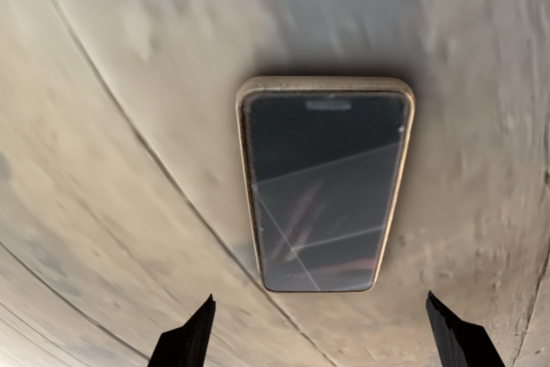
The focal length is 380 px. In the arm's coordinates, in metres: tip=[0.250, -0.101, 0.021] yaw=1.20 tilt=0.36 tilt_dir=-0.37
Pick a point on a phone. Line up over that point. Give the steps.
Phone: pixel (306, 156)
Going straight down, the gripper lands at: (318, 219)
Error right in the picture ≈ -0.007 m
Error up in the picture ≈ 0.042 m
Picture right, in the arm's axes = (cos(yaw), sin(yaw)) = (cos(1.20), sin(1.20)) = (0.362, 0.932)
Picture up, in the arm's axes = (-sin(yaw), cos(yaw)) = (-0.932, 0.362)
Move = error right × picture right + error up × picture up = -0.007 × (0.362, 0.932) + 0.042 × (-0.932, 0.362) = (-0.042, 0.009) m
New position = tip + move = (0.250, -0.101) + (-0.042, 0.009) = (0.208, -0.092) m
Distance to move = √((-0.042)² + 0.009²) = 0.043 m
Lined up to begin with (within 0.02 m)? 0.043 ≥ 0.02, so no
